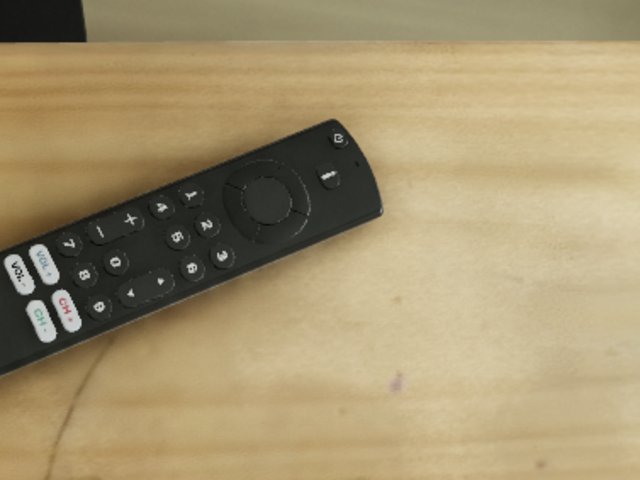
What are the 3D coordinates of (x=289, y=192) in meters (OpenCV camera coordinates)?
(-0.010, -0.016, 0.749)

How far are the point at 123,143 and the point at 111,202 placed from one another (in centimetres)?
2.1

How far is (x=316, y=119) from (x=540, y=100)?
0.084 m

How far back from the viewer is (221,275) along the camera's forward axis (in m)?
0.735

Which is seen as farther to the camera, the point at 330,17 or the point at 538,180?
the point at 330,17

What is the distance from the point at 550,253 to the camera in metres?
0.791

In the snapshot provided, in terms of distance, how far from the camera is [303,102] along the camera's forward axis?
777 millimetres

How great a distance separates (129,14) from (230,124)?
1044 millimetres

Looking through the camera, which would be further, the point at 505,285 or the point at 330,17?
the point at 330,17

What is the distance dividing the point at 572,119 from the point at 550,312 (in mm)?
72

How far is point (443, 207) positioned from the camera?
783 millimetres

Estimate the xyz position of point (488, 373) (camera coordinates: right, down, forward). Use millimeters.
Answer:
(57, 45, 772)

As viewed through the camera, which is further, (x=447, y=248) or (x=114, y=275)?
(x=447, y=248)

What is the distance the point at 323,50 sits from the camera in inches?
30.87

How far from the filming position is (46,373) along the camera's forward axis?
72.5 cm

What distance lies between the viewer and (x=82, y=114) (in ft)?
2.465

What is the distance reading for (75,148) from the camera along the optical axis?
74.7 centimetres
